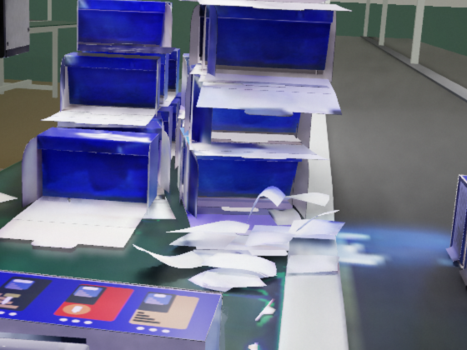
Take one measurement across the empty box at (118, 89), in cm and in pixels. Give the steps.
Actual size ≈ 13.4 cm
Endpoints: (60, 87), (159, 91)
Apparent size = √((159 - 60)² + (91 - 87)²) = 99 px
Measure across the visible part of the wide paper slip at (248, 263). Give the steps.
Actual size ≈ 5.7 cm
Endpoints: (210, 256), (275, 268)
Apparent size = √((275 - 210)² + (268 - 256)²) = 66 px
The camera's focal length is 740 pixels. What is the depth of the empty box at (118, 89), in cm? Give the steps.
Depth = focal length × actual size / apparent size = 740 × 13.4 / 99 = 100.2 cm
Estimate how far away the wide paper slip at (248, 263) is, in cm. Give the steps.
Depth = focal length × actual size / apparent size = 740 × 5.7 / 66 = 63.9 cm
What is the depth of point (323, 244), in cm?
69.8
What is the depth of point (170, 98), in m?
1.145
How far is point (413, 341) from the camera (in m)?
0.517
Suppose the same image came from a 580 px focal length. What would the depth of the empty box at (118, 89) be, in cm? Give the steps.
Depth = focal length × actual size / apparent size = 580 × 13.4 / 99 = 78.5 cm
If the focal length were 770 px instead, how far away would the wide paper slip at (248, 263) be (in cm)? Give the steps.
Depth = focal length × actual size / apparent size = 770 × 5.7 / 66 = 66.5 cm
